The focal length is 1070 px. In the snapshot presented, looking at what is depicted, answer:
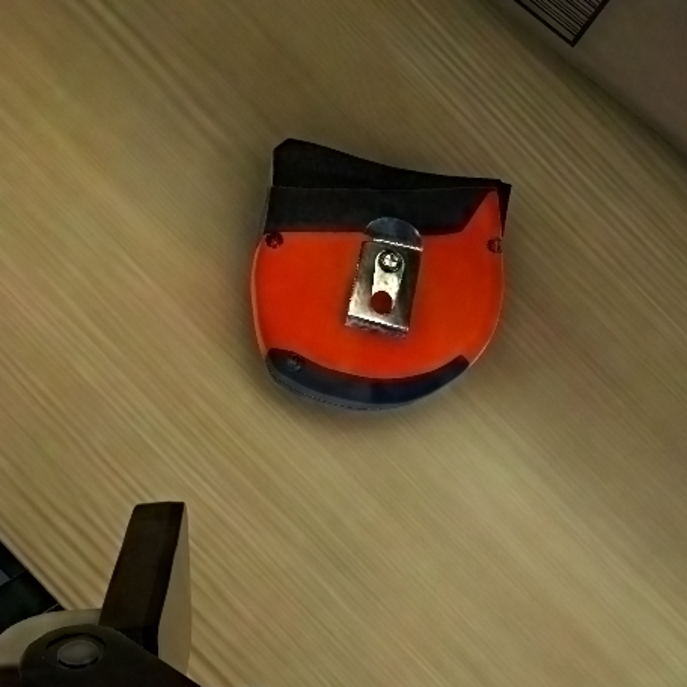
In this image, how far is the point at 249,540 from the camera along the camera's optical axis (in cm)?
35.6

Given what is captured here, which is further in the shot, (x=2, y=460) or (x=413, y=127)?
(x=413, y=127)

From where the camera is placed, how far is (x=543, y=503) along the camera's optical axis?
0.370 meters

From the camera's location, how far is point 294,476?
1.185ft

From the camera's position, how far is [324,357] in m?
0.328

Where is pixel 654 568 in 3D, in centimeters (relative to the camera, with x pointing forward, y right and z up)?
(37.1, 10.7, -7.8)

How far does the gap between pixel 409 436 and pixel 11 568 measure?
0.982 m

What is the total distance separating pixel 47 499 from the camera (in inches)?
13.79

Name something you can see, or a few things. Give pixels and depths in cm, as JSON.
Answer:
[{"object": "orange measuring tape", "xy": [412, 302], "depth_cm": 32.9}]

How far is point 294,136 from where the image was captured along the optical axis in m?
0.380

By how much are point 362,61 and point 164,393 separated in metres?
0.138

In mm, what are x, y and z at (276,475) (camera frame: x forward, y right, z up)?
(361, -23, -45)

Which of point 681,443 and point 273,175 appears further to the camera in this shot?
point 681,443

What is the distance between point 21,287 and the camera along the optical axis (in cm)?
36.0

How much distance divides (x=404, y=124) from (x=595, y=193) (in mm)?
73

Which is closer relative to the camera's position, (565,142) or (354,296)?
(354,296)

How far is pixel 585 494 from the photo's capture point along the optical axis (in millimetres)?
372

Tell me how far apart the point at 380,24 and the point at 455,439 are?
0.151 m
